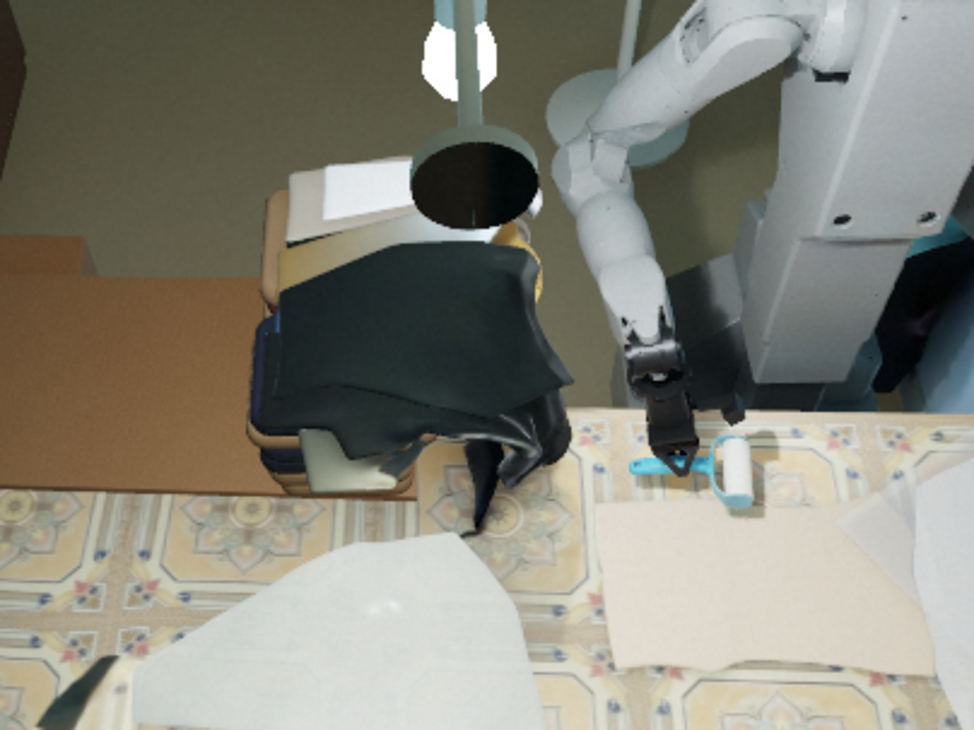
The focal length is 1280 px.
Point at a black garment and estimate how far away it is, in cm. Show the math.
Position in the image: (480, 352)
Edges: (279, 319), (544, 333)
Size in the image = √((544 - 279)² + (333 - 319)²) = 265 px
Real size ≈ 36.6 cm
Distance = focal length · real size / size in the image = 1280 · 36.6 / 265 = 176.8 cm
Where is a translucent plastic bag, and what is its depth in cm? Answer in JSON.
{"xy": [413, 675], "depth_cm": 176.3}
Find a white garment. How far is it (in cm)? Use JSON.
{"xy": [379, 179], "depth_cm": 189.3}
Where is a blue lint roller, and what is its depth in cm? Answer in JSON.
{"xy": [731, 451], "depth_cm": 189.6}
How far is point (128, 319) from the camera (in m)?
2.209
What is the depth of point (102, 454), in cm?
205.0
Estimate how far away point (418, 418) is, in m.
1.647
